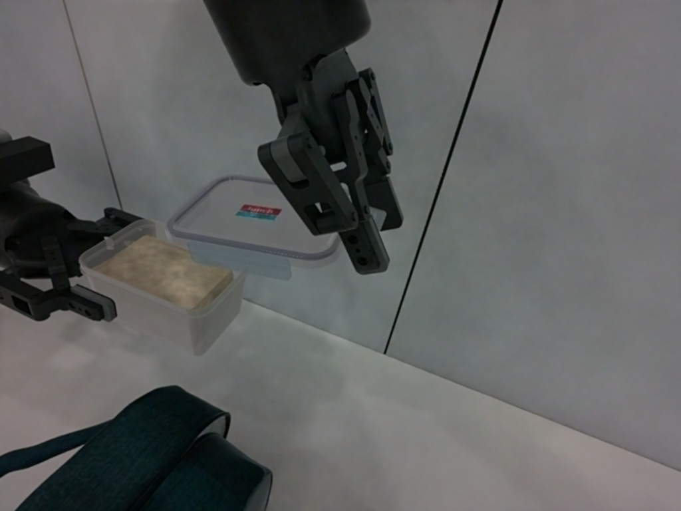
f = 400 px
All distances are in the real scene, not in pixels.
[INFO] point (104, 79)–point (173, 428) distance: 38.5 centimetres
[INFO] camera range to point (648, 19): 25.3 centimetres
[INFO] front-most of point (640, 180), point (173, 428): point (173, 428)
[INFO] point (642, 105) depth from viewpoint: 27.9 centimetres
